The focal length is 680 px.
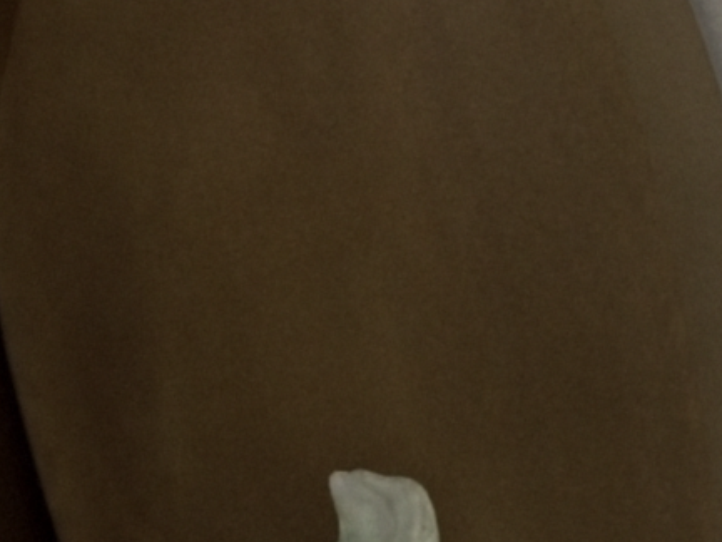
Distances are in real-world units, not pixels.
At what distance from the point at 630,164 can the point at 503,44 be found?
53 mm

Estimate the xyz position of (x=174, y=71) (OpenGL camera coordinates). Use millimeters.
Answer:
(-73, 79, -252)

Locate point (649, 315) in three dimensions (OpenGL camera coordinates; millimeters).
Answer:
(87, -13, -192)

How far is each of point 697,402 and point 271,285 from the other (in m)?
0.150

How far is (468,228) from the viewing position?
0.664 ft

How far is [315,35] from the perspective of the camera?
222 millimetres

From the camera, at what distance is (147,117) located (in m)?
0.260

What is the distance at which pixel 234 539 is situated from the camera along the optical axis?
0.257m

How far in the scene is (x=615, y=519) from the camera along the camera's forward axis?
0.192 metres

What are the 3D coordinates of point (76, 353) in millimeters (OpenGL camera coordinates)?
(-136, -39, -301)

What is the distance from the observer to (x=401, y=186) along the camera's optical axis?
0.691 feet

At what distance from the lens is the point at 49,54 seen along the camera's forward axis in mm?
294

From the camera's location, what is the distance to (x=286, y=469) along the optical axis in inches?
9.56

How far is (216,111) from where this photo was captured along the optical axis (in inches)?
9.63

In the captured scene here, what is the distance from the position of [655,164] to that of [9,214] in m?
0.327
